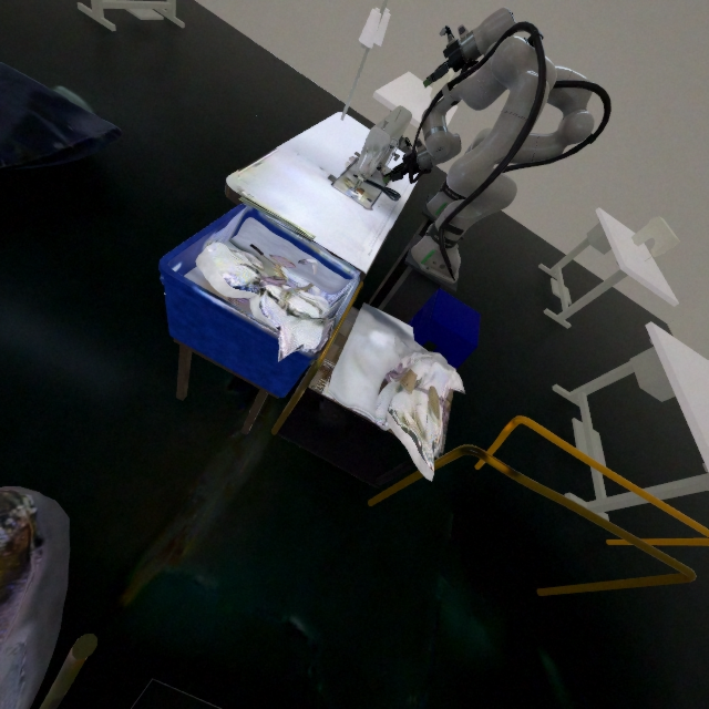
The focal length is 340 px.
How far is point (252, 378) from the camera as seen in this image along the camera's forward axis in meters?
1.074

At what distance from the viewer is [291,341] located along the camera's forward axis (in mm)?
862

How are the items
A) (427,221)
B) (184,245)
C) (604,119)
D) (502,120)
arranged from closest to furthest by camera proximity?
1. (184,245)
2. (502,120)
3. (604,119)
4. (427,221)

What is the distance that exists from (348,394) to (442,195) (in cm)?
108.7

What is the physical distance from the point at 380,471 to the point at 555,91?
1627 mm

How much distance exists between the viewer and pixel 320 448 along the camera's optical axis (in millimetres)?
1437

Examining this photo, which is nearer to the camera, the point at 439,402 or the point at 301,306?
the point at 301,306

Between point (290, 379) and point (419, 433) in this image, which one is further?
point (419, 433)

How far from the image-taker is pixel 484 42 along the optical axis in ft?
4.093

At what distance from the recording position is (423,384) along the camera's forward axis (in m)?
1.221

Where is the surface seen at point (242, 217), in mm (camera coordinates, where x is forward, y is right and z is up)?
(1112, -369, 448)

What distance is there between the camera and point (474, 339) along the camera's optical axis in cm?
175.1

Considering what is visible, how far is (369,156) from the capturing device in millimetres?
1316

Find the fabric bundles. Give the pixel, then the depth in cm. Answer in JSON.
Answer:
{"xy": [415, 432], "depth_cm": 108.0}

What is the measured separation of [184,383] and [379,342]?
77.0cm

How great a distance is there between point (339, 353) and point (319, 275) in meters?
0.285

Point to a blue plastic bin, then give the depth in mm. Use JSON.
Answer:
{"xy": [201, 312], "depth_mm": 908}

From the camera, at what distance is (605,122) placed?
4.069 feet

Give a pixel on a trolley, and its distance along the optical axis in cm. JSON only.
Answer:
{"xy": [325, 437], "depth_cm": 147.4}

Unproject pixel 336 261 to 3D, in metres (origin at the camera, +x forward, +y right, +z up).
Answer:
(1.138, -0.061, 0.310)
